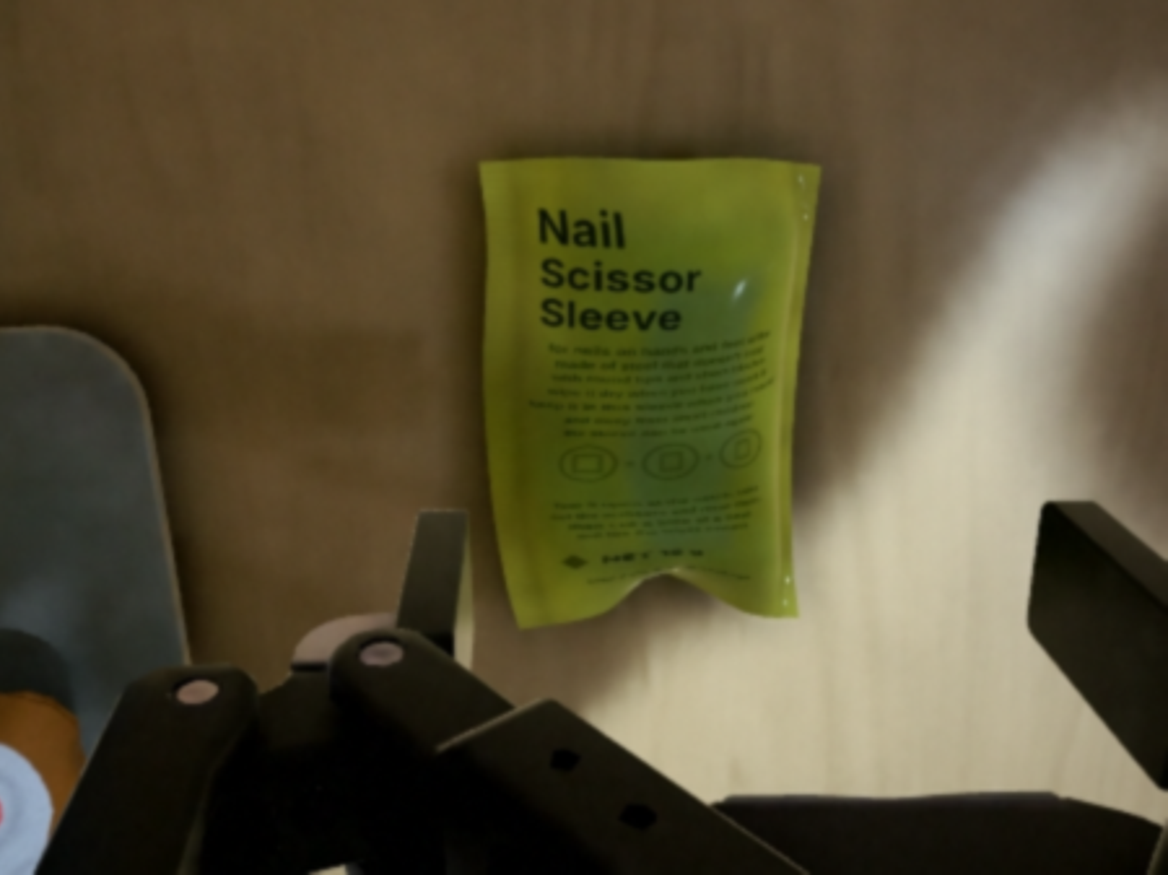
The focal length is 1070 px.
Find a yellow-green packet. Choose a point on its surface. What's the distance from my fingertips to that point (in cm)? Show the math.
Where the fingertips would meet: at (735, 534), depth ≈ 17.0 cm
Yellow-green packet: at (644, 333), depth ≈ 20.5 cm
Ahead = object depth - fingertip depth = 20.5 - 17.0 = 3.5 cm
Right of the fingertips ≈ -1.0 cm
Down from the fingertips ≈ -3.3 cm
Distance = √(ahead² + right² + down²) = √(3.5² + (-1.0)² + (-3.3)²) = 4.9 cm
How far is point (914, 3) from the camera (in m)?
0.204
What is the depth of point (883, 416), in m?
0.229
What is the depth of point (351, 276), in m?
0.222
